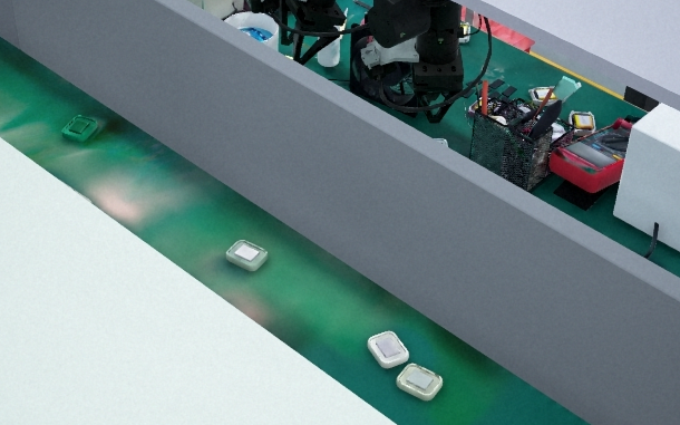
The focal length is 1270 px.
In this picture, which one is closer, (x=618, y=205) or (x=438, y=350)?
(x=438, y=350)

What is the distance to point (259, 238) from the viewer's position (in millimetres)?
1664

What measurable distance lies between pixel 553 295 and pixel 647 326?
0.091 metres

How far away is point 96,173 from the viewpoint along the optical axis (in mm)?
1757

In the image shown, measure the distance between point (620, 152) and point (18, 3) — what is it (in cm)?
81.9

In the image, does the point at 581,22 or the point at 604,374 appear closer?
the point at 604,374

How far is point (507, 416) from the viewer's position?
1.447 meters

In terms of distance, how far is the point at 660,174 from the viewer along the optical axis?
1613 millimetres

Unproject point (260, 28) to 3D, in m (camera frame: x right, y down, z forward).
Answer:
(-0.124, -0.286, 1.973)

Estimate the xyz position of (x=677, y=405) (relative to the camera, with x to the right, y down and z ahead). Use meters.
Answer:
(0.273, 0.156, 1.028)

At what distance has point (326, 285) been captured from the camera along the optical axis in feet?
5.253

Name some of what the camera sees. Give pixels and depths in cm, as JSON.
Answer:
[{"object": "red multimeter", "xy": [586, 164], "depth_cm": 169.4}, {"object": "pale green watch", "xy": [239, 250], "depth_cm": 162.8}]

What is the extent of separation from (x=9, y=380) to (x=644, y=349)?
1.625 ft

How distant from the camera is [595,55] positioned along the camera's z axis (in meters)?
1.252

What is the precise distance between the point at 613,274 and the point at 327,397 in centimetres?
25.8

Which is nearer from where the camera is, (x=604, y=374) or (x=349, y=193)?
(x=604, y=374)

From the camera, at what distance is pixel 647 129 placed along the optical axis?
1.601m

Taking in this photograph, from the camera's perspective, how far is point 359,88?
190.2cm
